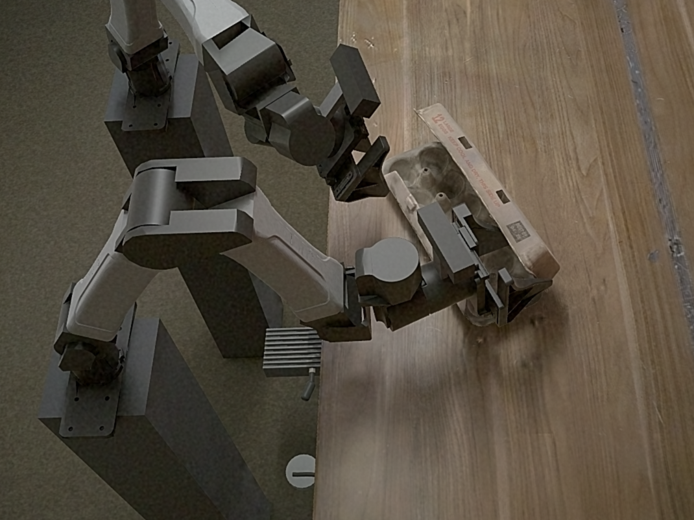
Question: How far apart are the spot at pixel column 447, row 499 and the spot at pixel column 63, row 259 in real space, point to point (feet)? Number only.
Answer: 5.3

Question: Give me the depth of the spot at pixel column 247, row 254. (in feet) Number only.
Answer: 2.8

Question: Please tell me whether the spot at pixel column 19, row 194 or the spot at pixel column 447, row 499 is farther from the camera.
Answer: spot at pixel column 19, row 194

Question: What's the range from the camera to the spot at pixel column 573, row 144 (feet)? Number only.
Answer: 4.1

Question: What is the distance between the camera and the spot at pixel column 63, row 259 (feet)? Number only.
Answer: 7.6

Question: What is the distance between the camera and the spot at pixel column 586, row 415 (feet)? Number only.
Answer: 3.4

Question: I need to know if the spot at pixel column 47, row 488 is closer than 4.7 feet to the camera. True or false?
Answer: False.

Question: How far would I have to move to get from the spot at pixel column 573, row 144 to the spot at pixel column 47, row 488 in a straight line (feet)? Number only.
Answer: 4.7

